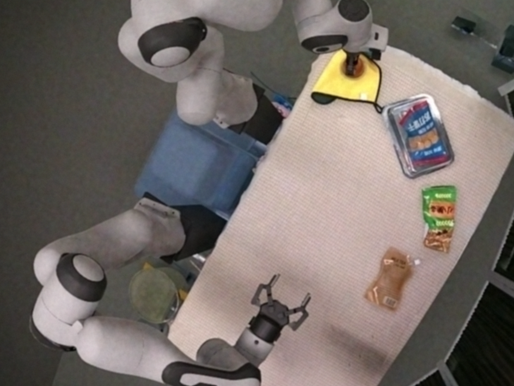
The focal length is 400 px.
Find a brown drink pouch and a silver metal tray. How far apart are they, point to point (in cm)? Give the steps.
Brown drink pouch: at (387, 291), depth ≈ 121.0 cm
Silver metal tray: at (396, 109), depth ≈ 124.5 cm
Offset across the image ≈ 57.4 cm
Depth offset = 124.5 − 121.0 = 3.5 cm
Straight-line distance = √(offset across the image² + depth offset²) = √(57.4² + 3.5²) = 57.5 cm
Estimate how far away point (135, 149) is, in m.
2.12
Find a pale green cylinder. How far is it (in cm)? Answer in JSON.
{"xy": [164, 286], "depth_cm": 187.7}
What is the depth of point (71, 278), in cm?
60.7
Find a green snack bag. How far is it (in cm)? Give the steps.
Pixel: (435, 233)
Edge pixels: (439, 185), (439, 251)
Size in pixels = 251 − 185 = 66 px
True size ≈ 20.6 cm
Depth = focal length × true size ÷ size in pixels = 400 × 20.6 ÷ 66 = 124.8 cm
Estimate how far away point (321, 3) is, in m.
0.86
